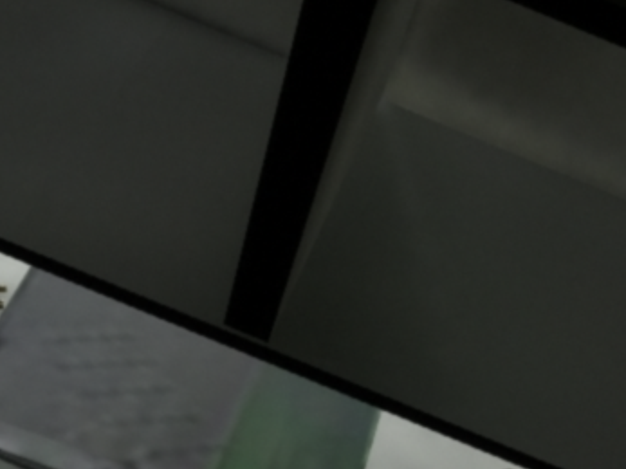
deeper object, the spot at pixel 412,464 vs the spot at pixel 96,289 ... The spot at pixel 412,464
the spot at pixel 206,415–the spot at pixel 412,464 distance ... 0.407 m
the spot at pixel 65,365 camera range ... 1.112 m
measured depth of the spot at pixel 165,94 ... 0.803 m
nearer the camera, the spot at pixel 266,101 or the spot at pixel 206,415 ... The spot at pixel 266,101
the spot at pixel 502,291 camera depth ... 0.752 m
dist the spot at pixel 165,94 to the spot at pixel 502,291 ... 0.301 m
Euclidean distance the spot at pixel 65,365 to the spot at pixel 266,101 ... 0.445 m
